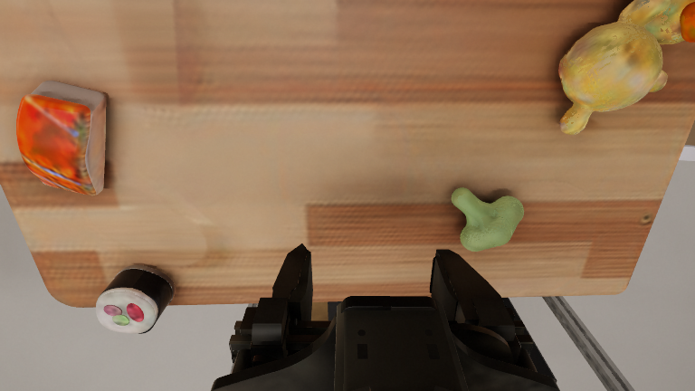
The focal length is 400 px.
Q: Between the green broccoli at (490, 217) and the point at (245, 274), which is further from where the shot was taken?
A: point at (245, 274)
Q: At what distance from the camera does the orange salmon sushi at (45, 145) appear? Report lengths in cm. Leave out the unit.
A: 19.1
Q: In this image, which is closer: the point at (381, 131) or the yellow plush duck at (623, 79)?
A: yellow plush duck at (623, 79)
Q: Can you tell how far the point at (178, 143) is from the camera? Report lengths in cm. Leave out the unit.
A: 22.0
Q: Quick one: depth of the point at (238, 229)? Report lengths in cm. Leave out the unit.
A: 24.7
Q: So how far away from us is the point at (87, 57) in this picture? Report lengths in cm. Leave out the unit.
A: 19.9
